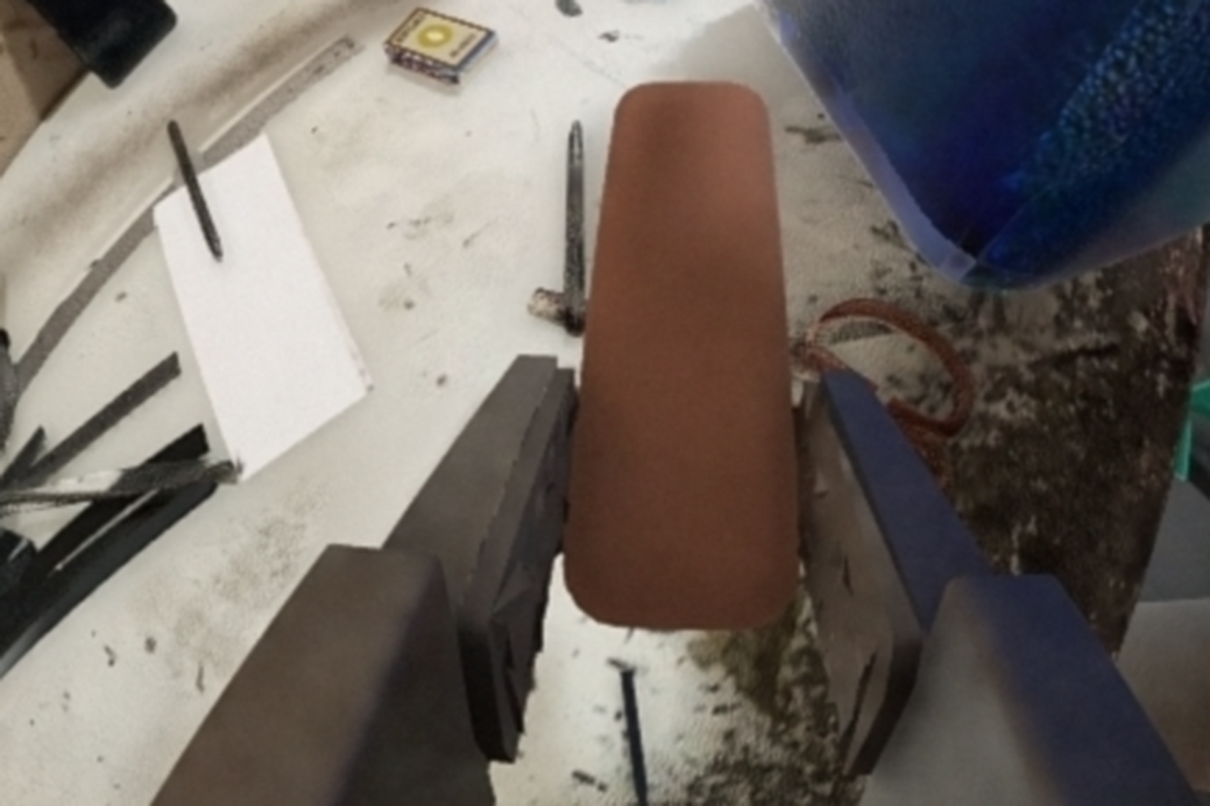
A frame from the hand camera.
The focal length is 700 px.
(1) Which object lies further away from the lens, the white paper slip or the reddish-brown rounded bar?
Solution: The white paper slip is the more distant one.
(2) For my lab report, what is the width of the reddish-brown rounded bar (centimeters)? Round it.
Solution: Just about 2 centimetres.
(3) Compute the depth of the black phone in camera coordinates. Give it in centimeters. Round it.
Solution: 29 centimetres or so.
